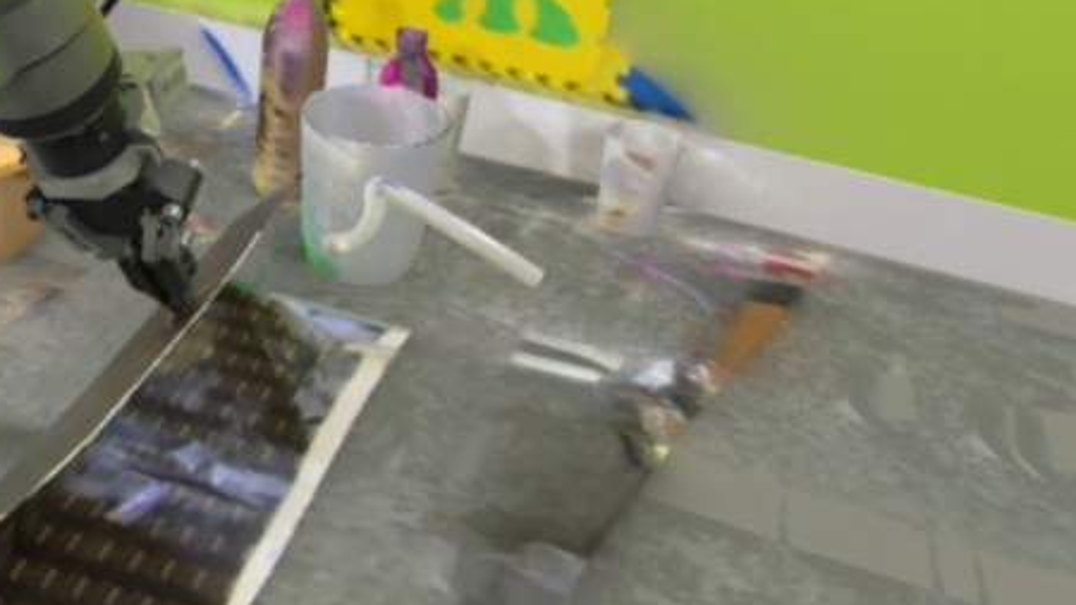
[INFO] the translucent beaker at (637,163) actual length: 12.0 cm
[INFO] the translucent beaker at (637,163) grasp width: 6.7 cm
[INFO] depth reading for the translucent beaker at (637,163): 104.7 cm
